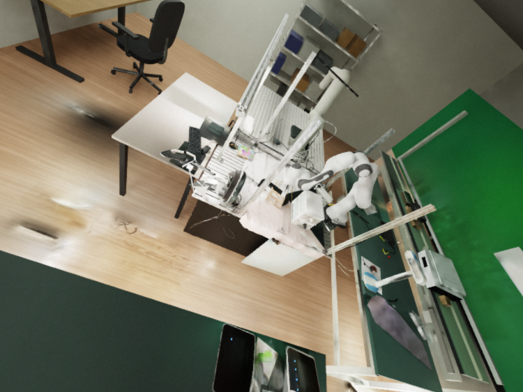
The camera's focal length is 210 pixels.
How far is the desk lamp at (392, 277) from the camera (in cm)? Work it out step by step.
True size ~ 41.8 cm
Edge pixels: (368, 289), (420, 265)
Size in the image = sqrt((420 - 368)**2 + (289 - 265)**2) = 57 px
Depth = focal length * true size / size in the image = 210 * 41.8 / 57 = 154.0 cm
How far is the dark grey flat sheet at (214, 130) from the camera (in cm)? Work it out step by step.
True size ~ 23.7 cm
Edge pixels: (201, 124), (226, 137)
Size in the image = sqrt((226 - 201)**2 + (137 - 124)**2) = 28 px
Depth = focal length * true size / size in the image = 210 * 23.7 / 28 = 177.8 cm
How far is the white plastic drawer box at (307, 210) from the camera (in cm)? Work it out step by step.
True size ~ 26.0 cm
Edge pixels: (291, 210), (323, 210)
Size in the image = 323 - 291 = 32 px
Depth = focal length * true size / size in the image = 210 * 26.0 / 32 = 170.6 cm
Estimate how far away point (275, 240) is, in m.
1.614
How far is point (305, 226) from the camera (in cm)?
164.2
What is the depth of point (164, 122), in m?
1.678
